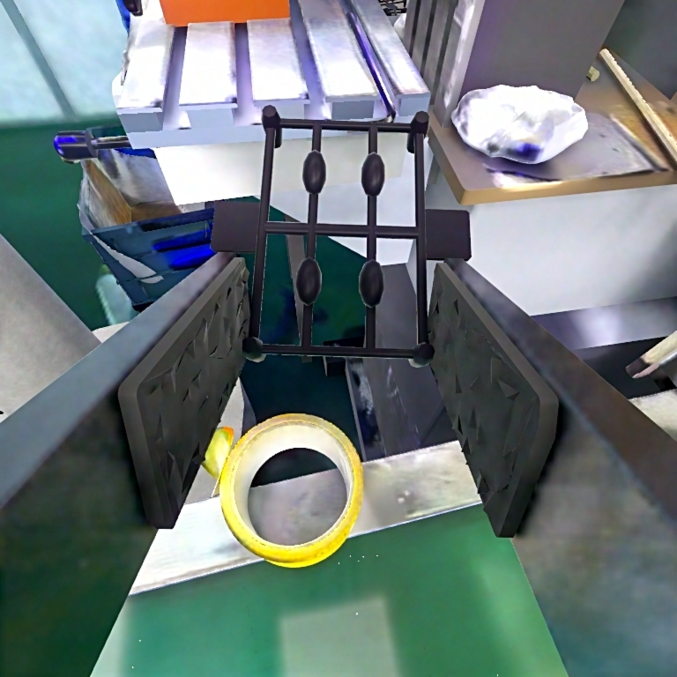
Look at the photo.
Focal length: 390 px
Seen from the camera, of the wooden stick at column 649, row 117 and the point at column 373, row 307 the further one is the wooden stick at column 649, row 117.
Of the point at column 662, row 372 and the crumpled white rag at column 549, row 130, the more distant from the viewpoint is the point at column 662, row 372.
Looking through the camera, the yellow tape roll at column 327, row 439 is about 27.8 centimetres away.
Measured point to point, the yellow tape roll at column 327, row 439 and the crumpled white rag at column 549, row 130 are 25.3 centimetres apart.
